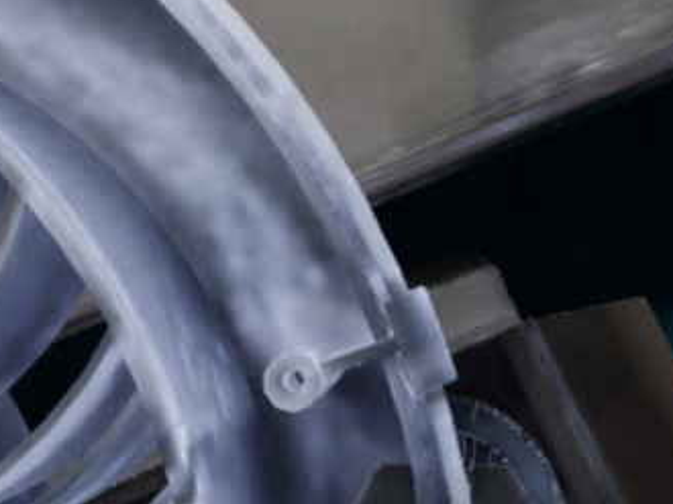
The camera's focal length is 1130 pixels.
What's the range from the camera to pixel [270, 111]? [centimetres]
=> 9.0 centimetres.
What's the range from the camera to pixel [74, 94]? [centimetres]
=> 12.1 centimetres.
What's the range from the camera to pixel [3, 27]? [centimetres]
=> 12.2 centimetres.
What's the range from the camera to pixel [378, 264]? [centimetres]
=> 8.9 centimetres.
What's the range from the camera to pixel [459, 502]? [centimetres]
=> 8.8 centimetres.
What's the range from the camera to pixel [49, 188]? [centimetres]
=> 9.4 centimetres.
